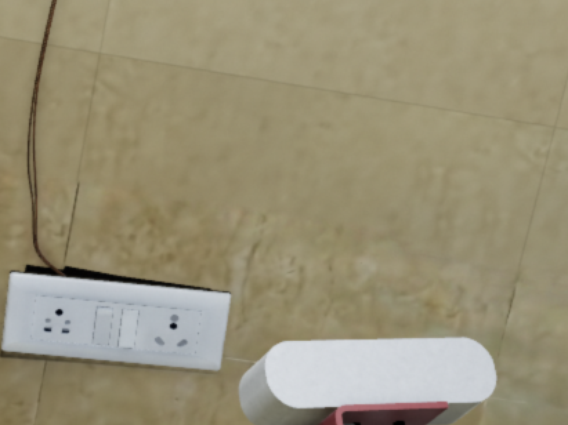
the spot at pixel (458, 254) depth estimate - 260cm
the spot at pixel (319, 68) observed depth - 250cm
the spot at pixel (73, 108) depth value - 251cm
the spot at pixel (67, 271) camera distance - 259cm
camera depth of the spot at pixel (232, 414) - 266cm
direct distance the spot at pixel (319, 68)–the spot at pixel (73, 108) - 24cm
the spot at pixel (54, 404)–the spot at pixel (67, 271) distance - 15cm
